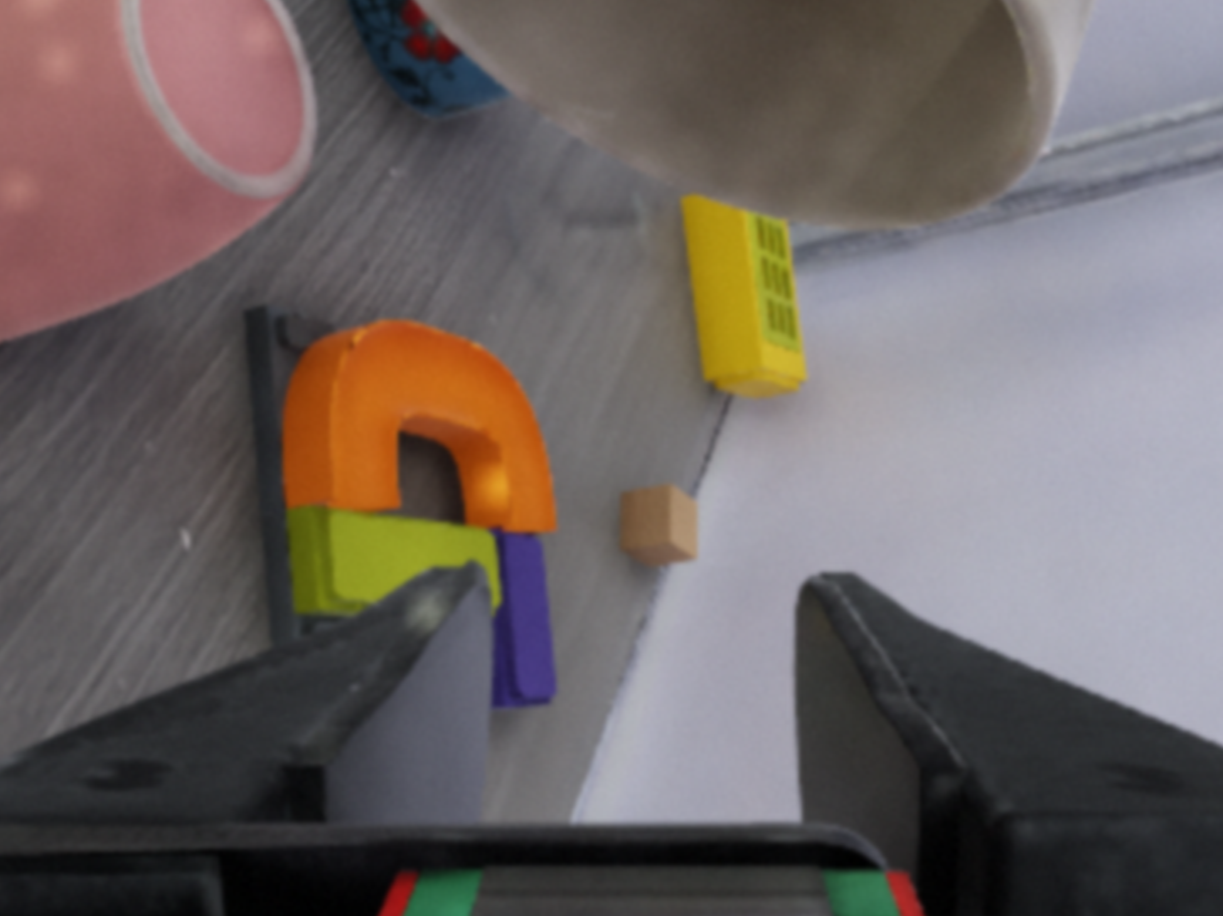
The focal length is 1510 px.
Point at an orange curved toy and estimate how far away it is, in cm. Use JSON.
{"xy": [439, 392], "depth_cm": 52.2}
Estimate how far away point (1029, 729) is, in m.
0.11
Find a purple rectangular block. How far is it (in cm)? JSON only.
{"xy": [513, 685], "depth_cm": 53.1}
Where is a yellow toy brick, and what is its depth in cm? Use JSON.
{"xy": [763, 335], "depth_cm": 76.7}
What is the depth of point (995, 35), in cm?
20.8
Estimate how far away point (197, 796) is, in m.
0.09
